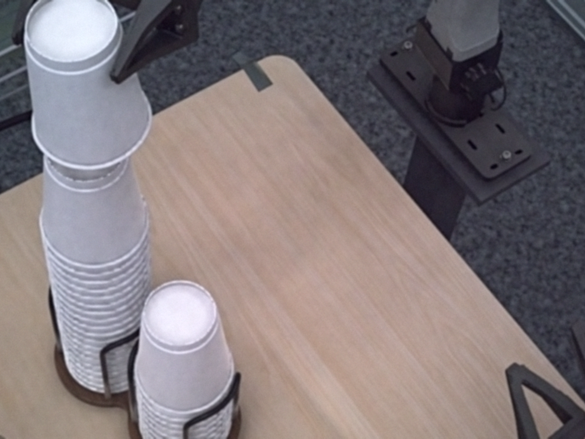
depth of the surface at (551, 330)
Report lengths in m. The photo places the surface at (551, 330) at a depth of 2.15 metres.
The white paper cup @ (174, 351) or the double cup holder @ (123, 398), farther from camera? Comparing the white paper cup @ (174, 351) with the double cup holder @ (123, 398), the object at greater depth is the double cup holder.
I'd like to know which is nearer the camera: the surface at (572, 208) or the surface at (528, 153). Depth-wise, of the surface at (572, 208) and the surface at (528, 153), the nearer is the surface at (528, 153).
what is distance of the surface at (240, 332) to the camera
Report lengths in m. From the viewpoint of this photo, the surface at (240, 332) is 1.32 metres away.
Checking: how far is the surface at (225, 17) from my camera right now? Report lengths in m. The scene depth at the surface at (225, 17) is 2.44 metres.
